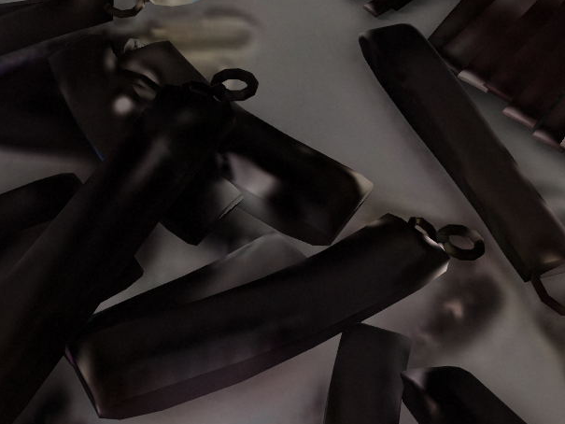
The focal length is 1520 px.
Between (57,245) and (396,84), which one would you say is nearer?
(57,245)

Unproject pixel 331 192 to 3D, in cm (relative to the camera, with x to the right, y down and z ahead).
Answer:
(1.7, -0.7, 52.4)

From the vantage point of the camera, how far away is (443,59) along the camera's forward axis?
1.956 ft

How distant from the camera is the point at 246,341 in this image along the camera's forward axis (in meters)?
0.464

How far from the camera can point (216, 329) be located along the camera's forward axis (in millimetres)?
465

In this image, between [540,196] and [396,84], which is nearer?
[540,196]

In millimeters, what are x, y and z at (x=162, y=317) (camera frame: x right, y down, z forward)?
(-37, 32, 466)

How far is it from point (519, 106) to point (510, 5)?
0.056 meters

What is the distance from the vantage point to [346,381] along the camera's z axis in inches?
18.40

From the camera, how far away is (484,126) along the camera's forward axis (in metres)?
0.562

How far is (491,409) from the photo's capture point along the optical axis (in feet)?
1.517

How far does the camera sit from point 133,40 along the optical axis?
1.905ft

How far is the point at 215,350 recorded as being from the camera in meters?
0.459

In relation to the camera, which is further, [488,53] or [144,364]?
[488,53]

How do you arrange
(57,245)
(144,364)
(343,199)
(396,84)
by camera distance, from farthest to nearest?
(396,84) → (343,199) → (57,245) → (144,364)

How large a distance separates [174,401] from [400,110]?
0.573 ft

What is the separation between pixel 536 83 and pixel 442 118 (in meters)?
0.050

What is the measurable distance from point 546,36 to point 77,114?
0.624 ft

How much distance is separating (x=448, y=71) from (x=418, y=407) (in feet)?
0.532

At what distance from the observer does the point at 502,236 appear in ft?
1.735

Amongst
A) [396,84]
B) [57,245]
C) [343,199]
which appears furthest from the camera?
[396,84]

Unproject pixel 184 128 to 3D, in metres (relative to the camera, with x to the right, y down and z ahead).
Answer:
(-0.033, -0.028, 0.508)

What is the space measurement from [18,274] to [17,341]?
27 mm
